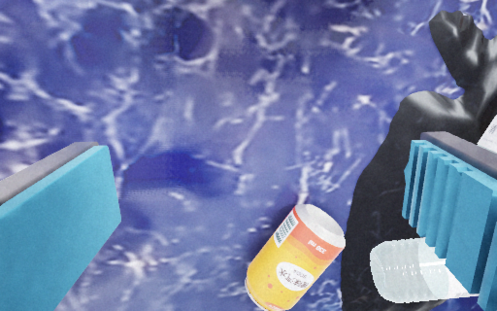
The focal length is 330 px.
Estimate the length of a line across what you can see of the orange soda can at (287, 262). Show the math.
Real size ≈ 12.5 cm
Opposite edges: (254, 302), (329, 215)
Size in the image = √((329 - 254)² + (302 - 215)²) = 115 px
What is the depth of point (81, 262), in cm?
6.7
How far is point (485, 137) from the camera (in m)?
0.313
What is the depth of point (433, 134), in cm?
7.6
